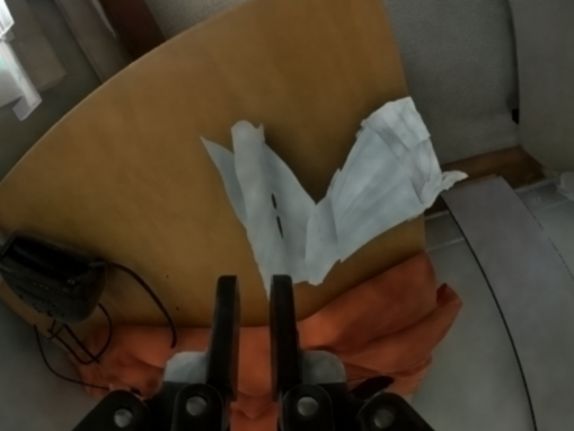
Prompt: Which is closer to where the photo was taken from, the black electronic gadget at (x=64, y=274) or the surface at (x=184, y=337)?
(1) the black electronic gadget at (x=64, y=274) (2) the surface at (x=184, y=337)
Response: 1

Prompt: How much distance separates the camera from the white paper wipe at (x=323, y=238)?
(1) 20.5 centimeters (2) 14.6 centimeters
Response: 2

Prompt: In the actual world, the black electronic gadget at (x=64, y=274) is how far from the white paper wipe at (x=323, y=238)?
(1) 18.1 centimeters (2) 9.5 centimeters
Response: 1

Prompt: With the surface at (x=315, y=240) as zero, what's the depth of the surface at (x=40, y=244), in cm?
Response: 2.2 centimeters

